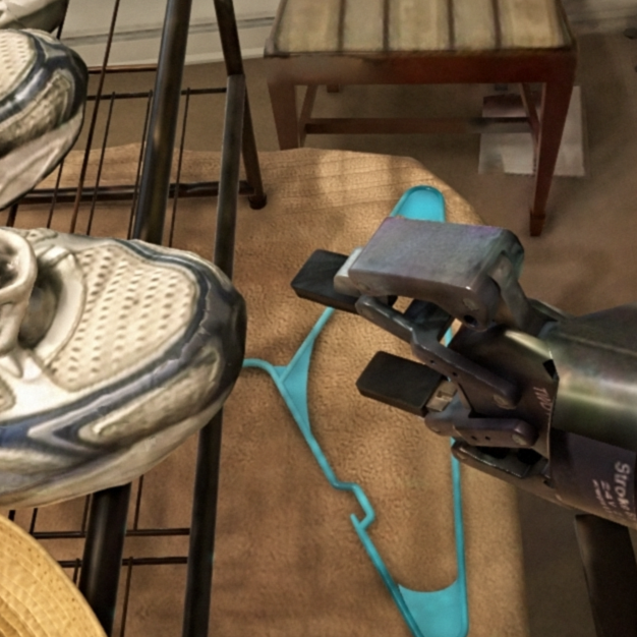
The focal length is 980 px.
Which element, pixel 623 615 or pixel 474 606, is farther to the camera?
pixel 623 615

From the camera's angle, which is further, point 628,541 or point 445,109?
point 445,109

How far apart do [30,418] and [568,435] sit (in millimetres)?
181

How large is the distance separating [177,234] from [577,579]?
2.925 feet

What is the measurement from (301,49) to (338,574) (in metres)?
1.06

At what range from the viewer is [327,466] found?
0.71 meters

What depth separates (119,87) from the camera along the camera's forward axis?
2.21 meters

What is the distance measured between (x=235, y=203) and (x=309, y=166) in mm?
231

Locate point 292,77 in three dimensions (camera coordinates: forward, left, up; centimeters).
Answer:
(157.6, 4.2, 38.8)

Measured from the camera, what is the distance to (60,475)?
1.148 feet

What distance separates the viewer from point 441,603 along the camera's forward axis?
64.4 cm

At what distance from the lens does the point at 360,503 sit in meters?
0.69

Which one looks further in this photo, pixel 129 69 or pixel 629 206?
pixel 629 206

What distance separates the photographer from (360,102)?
2.12 metres

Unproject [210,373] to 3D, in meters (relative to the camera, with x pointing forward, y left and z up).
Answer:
(0.347, 0.038, -0.020)

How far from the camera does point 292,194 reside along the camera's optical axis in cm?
88.5

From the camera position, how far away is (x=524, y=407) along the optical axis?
34.9 centimetres
